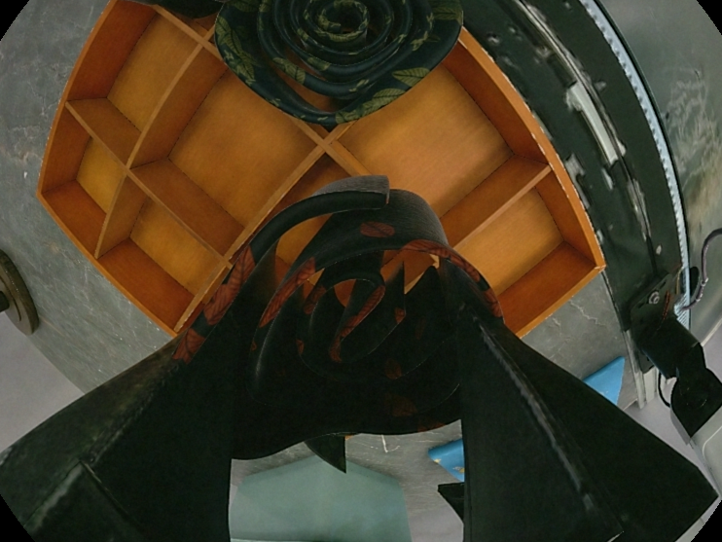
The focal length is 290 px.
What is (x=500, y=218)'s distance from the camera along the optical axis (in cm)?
18.6

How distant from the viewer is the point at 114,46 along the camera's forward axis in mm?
104

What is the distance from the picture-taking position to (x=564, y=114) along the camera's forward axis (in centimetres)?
14.9

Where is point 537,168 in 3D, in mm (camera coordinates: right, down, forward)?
(96, -55, 134)

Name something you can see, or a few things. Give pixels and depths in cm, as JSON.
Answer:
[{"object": "rolled dark necktie", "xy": [391, 350], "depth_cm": 11.1}]

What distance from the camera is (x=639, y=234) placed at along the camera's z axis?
188 millimetres

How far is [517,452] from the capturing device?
1.68 inches

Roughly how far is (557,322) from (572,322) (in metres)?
0.02

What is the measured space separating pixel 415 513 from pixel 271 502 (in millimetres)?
424

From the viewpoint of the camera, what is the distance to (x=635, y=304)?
8.55 inches

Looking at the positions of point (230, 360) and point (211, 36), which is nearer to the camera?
point (230, 360)

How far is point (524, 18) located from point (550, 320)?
254 millimetres

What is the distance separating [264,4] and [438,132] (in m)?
0.12

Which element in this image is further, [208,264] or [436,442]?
[436,442]

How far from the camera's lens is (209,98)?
14.8 centimetres

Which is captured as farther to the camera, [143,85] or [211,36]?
[143,85]

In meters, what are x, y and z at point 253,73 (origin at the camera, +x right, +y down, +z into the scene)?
(-0.047, -0.085, 0.102)

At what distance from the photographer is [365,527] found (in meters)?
0.27
